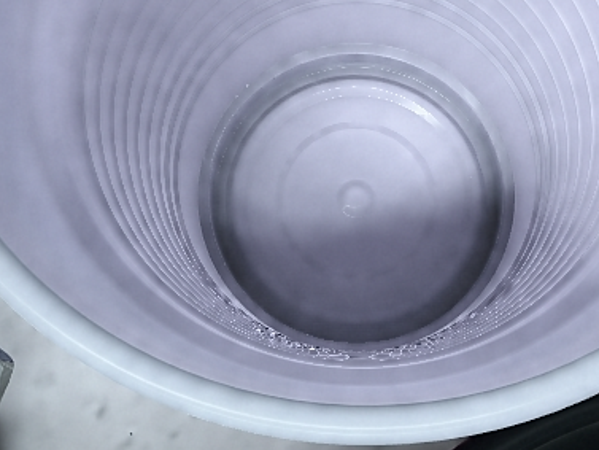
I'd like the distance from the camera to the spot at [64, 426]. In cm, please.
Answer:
About 21.5 cm from the camera.
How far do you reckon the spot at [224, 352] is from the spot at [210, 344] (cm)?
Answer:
Best guess: 0.2 cm.
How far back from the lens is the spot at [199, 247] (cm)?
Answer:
It's about 20.5 cm away.
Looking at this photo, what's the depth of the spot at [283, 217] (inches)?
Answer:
It's about 8.6 in away.
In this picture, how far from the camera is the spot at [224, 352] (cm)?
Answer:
Somewhere near 12.9 cm.
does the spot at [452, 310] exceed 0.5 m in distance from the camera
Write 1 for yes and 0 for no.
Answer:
0
